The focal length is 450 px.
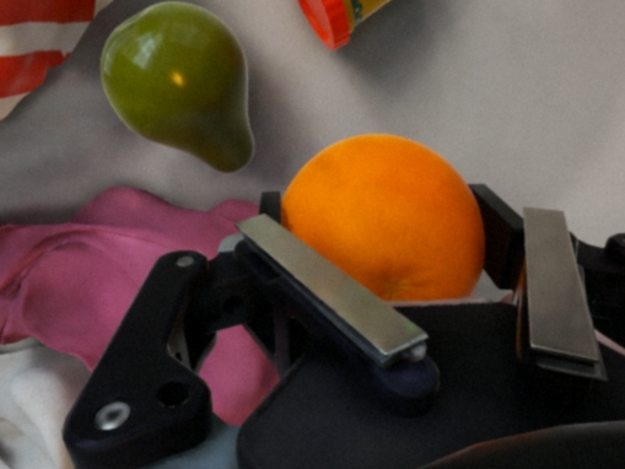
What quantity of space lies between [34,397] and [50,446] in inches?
1.15

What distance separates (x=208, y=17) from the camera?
0.18 m

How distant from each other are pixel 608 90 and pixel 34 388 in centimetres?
36.9

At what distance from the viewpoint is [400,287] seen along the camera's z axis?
14.1 cm

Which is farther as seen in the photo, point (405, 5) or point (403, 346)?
point (405, 5)

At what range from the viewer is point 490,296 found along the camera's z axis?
0.33 meters

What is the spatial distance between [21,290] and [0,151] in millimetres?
81

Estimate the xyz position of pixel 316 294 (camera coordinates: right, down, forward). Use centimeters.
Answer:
(0.1, 1.2, 9.0)

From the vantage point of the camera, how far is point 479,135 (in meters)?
0.26

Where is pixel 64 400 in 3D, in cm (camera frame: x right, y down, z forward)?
(-14.8, 9.9, 26.3)

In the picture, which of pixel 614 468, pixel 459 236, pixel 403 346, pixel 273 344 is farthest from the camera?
pixel 459 236

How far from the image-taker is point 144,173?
10.21 inches

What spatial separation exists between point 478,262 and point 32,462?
0.38 metres

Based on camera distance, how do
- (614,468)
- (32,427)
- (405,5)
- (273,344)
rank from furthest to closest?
(32,427), (405,5), (273,344), (614,468)

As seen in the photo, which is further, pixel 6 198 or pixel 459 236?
pixel 6 198

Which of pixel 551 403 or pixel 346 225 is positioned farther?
pixel 346 225

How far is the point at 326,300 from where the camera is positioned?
0.09 m

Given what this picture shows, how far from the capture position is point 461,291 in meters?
0.14

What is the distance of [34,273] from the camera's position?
0.814 ft

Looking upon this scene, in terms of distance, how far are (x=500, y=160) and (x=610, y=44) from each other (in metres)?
0.08

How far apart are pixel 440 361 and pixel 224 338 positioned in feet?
0.51

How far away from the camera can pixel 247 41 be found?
227 millimetres

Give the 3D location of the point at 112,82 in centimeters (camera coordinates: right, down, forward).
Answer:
(-8.4, -6.3, 18.1)
